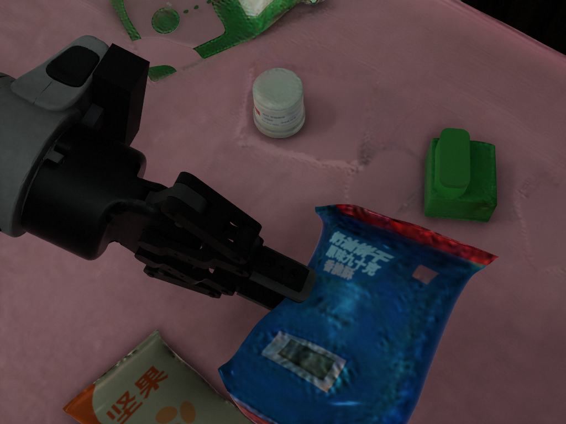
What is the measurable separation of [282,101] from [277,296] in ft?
0.862

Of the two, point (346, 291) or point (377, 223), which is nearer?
point (346, 291)

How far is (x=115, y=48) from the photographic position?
0.415 metres

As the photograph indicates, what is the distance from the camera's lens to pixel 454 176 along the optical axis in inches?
23.73

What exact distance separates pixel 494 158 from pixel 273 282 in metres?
0.319

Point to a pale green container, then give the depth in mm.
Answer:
(266, 121), 677 mm

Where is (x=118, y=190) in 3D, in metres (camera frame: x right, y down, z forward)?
(-0.094, -0.012, 0.391)

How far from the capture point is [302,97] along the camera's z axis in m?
0.668

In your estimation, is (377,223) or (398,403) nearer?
(398,403)

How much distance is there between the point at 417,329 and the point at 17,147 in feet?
0.818

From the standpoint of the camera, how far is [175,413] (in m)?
0.552

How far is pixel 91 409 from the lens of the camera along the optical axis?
0.547 meters

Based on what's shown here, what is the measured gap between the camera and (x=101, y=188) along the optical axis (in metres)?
0.390

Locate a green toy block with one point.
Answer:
[449, 186]

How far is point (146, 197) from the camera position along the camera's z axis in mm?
396

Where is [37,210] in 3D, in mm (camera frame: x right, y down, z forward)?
(-140, -1, 391)

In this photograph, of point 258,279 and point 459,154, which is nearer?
point 258,279

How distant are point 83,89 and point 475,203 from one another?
14.38 inches

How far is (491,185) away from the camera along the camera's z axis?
62.6 centimetres
